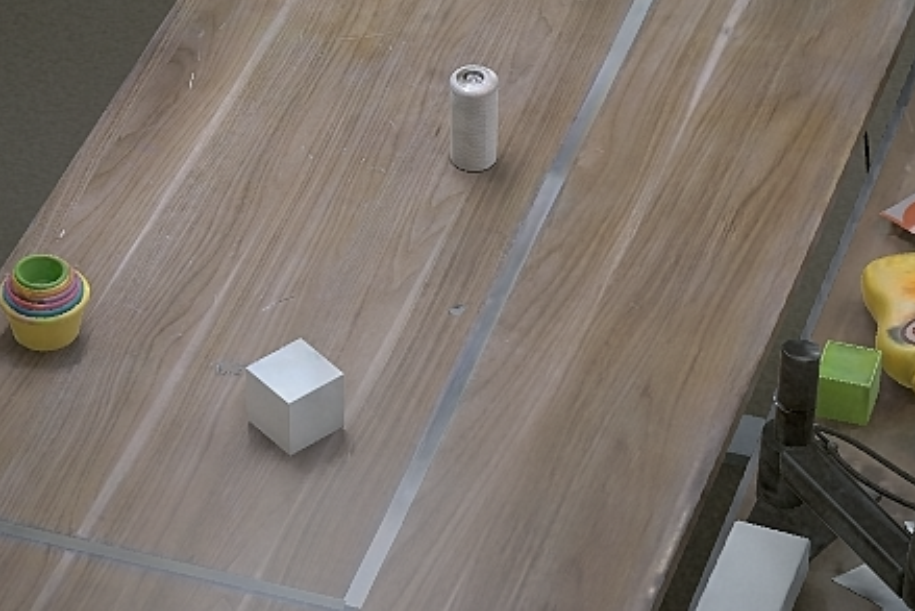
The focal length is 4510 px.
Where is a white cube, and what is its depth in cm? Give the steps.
Position in the image: (288, 403)
Edges: (271, 352), (319, 439)
Span in the image = sqrt((319 - 271)^2 + (439 - 352)^2) = 99 px
Real span ≈ 9.3 cm
Depth = focal length * real span / span in the image = 4510 * 9.3 / 99 = 423.7 cm
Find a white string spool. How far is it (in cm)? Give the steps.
Position in the image: (480, 149)
Edges: (474, 64), (474, 172)
Span in the image = 172 - 64 = 108 px
Real span ≈ 11.3 cm
Depth = focal length * real span / span in the image = 4510 * 11.3 / 108 = 471.9 cm
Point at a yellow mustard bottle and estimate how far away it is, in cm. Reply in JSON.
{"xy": [901, 284], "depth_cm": 437.2}
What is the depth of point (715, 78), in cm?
464.6
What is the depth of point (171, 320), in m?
4.347
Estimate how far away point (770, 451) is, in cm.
414.0
